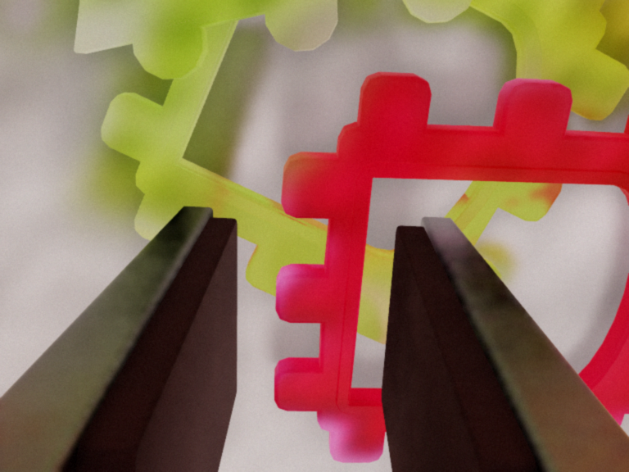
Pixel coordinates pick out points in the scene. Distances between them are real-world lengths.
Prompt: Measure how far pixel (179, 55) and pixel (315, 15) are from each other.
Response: roughly 0.6 inches

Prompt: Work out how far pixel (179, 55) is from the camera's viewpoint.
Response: roughly 2.7 inches

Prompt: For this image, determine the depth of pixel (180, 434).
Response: roughly 1.7 inches

